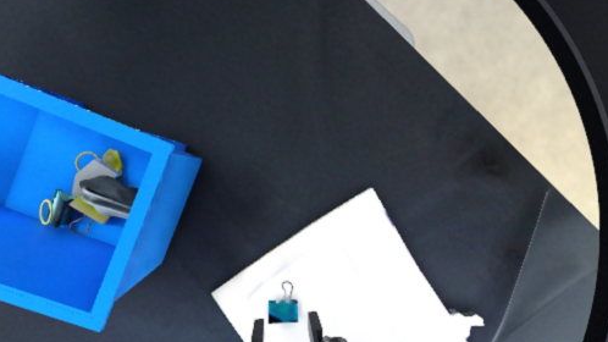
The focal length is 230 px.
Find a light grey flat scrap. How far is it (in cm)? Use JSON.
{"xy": [90, 172], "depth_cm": 18.5}
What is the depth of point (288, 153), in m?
0.21
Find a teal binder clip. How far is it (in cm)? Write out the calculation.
Position in the image: (60, 207)
Edge pixels: (60, 225), (63, 192)
Span in pixels = √((63 − 60)² + (225 − 192)²) = 33 px
True span ≈ 2.8 cm
Distance = focal length × true span ÷ span in pixels = 230 × 2.8 ÷ 33 = 19.5 cm
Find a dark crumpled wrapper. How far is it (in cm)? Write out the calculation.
Position in the image: (115, 202)
Edge pixels: (98, 212), (112, 177)
Span in pixels = √((112 − 98)² + (212 − 177)²) = 38 px
True span ≈ 2.9 cm
Distance = focal length × true span ÷ span in pixels = 230 × 2.9 ÷ 38 = 17.6 cm
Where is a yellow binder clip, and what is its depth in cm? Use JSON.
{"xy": [84, 205], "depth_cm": 18.0}
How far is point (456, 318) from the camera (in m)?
0.22
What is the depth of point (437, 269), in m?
0.22
